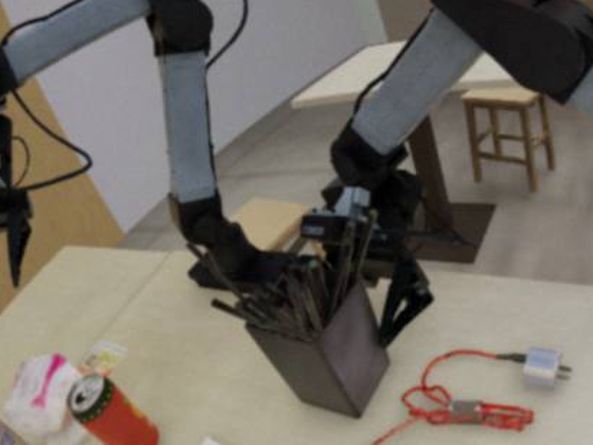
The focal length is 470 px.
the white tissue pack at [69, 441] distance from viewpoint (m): 0.554
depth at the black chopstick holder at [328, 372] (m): 0.393
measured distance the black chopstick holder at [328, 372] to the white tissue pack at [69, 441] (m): 0.423
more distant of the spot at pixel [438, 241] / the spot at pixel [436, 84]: spot at pixel [438, 241]
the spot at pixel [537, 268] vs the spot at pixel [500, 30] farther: spot at pixel [537, 268]
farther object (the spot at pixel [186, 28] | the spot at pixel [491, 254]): spot at pixel [491, 254]
